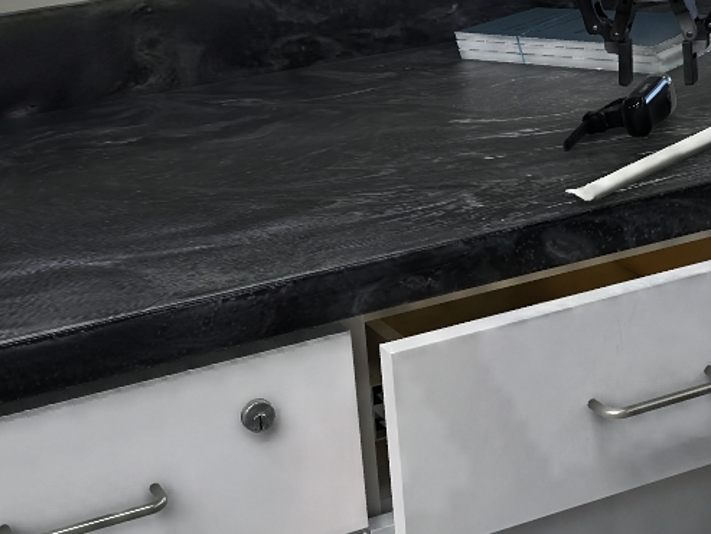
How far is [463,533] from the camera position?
42.75 inches

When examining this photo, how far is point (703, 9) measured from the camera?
1.764 m

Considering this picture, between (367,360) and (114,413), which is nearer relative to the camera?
(114,413)

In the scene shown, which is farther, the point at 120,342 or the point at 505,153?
the point at 505,153

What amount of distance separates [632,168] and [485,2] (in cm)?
59.9

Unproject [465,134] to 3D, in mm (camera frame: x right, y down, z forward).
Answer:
(95, -114, 1331)

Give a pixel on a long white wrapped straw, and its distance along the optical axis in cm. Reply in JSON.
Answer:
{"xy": [651, 168], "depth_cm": 117.1}

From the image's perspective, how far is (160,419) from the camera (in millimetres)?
1022

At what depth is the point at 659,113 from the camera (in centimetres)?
128.9

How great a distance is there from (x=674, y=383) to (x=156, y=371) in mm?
381

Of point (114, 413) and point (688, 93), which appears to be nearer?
point (114, 413)

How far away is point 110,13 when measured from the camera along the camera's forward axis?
1.542m

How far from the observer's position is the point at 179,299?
1005mm

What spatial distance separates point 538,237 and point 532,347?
83 millimetres

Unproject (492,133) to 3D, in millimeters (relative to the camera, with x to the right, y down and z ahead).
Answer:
(118, -115, 1329)

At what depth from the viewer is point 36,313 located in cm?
100.2

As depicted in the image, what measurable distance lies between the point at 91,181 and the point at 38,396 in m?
0.324

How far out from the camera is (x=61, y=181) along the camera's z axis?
129.8cm
